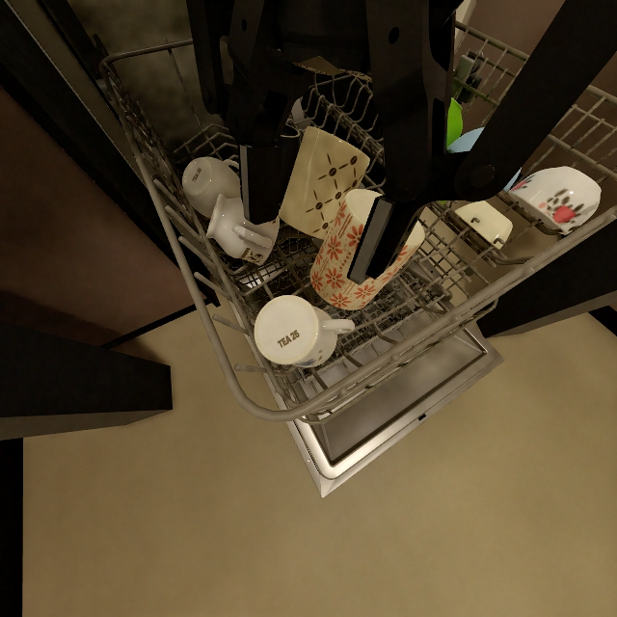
Looking at this photo, what's the depth of the surface at (203, 381)? Answer in a sentence.
Looking through the camera, the surface at (203, 381) is about 0.694 meters away.

What is the depth value of the white floral bowl located at (555, 199)? Answer in a sentence.
The white floral bowl located at (555, 199) is at a depth of 0.250 meters.

is the cream bowl located at (492, 229) behind the dishwasher rack located at (451, 318) depth-wise
True or false?
true

Is the white cup located at (316, 335) less than 0.07 meters away from where the picture was taken? True or false?
false

Do you think the surface at (532, 422) or the surface at (514, 95) is closer to the camera? Answer in a sentence.
Of the surface at (532, 422) and the surface at (514, 95), the one in front from the camera's view is the surface at (514, 95).

How far is the surface at (220, 548) from me, looking through this camera? Answer in a sentence.
Looking through the camera, the surface at (220, 548) is about 0.530 meters away.

Find the depth of the surface at (518, 304). Answer in a sentence.
The z-distance from the camera to the surface at (518, 304) is 0.620 meters.

Guess how far the surface at (145, 285) is from the lens. Answer in a sentence.
Seen from the camera, the surface at (145, 285) lies at a depth of 0.566 meters.

